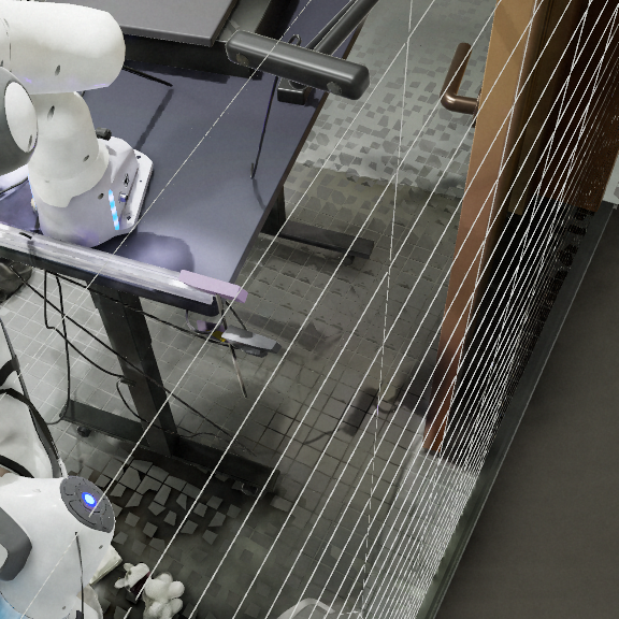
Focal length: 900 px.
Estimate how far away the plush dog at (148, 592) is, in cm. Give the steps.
Physical size ≈ 15.9 cm
Endpoints: (117, 580), (182, 605)
Apparent size = sqrt((182 - 117)^2 + (605 - 580)^2) = 70 px
Depth = focal length * physical size / apparent size = 900 * 15.9 / 70 = 204.4 cm
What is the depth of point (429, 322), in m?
2.374
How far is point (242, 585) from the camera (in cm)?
202.3
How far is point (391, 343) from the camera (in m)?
2.350
